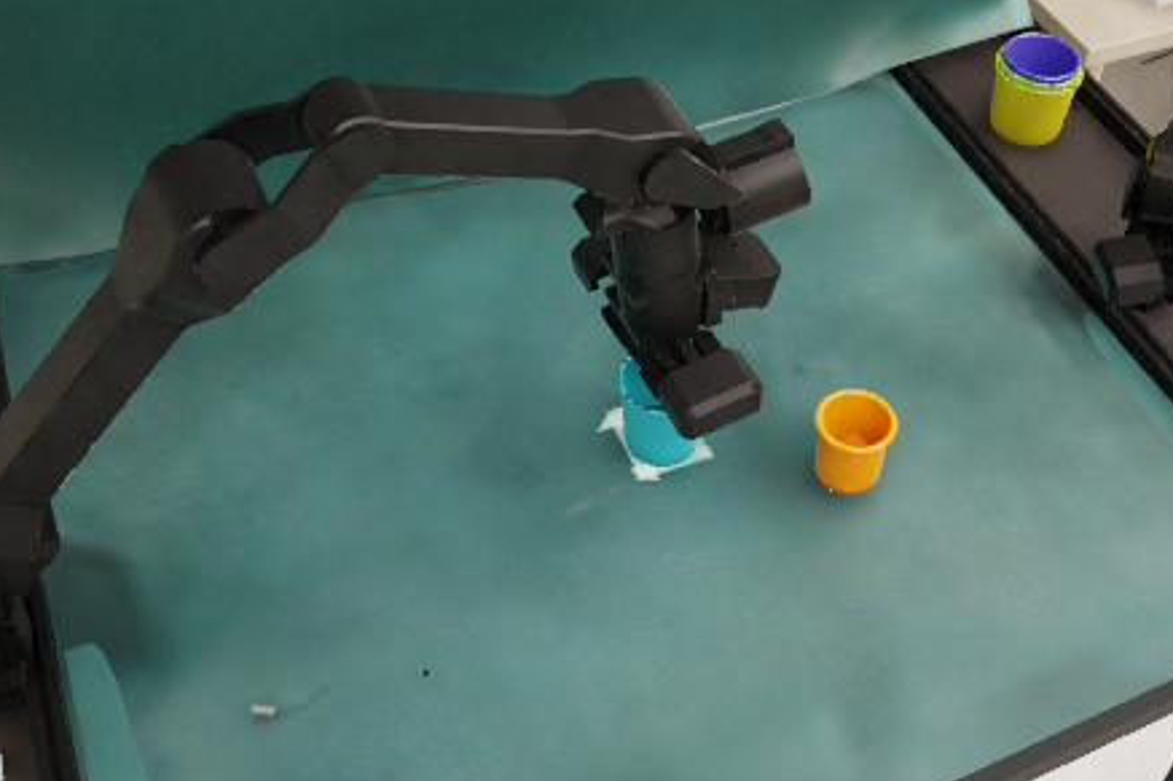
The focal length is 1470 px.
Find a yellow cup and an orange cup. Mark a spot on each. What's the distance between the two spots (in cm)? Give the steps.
Yellow cup: pixel (1018, 106), depth ≈ 139.2 cm
Orange cup: pixel (857, 409), depth ≈ 109.4 cm
Gap in the image plane ≈ 30.6 cm
Depth gap = 139.2 - 109.4 = 29.8 cm
Distance = √(gap in the image plane² + depth gap²) = √(30.6² + 29.8²) = 42.7 cm
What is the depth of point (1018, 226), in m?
1.335
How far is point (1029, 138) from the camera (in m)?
1.415
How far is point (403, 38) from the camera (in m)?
1.238
